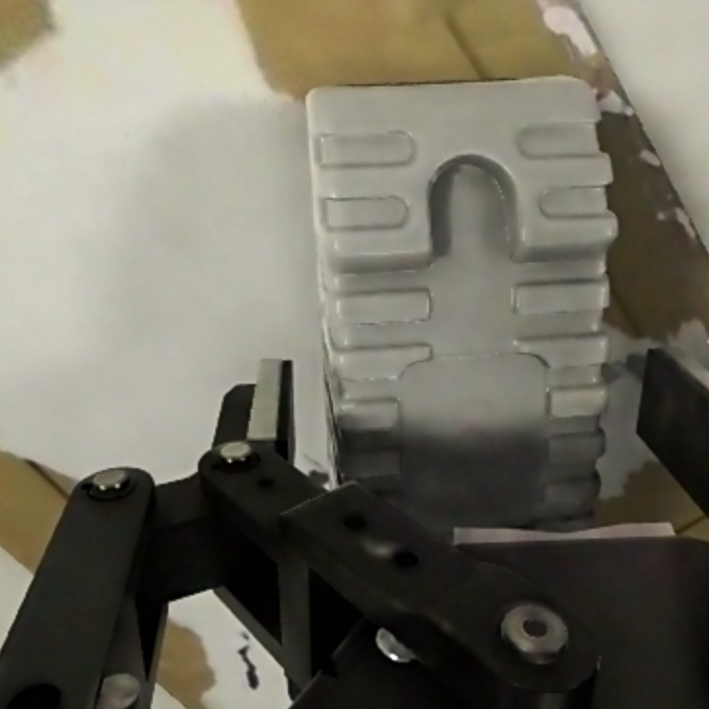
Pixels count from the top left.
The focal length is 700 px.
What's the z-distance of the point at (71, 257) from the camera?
Approximately 17.4cm.
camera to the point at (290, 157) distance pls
It's about 16.9cm away.
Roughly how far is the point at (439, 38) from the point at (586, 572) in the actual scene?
About 12.4cm.
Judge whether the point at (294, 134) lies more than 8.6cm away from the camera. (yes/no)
yes
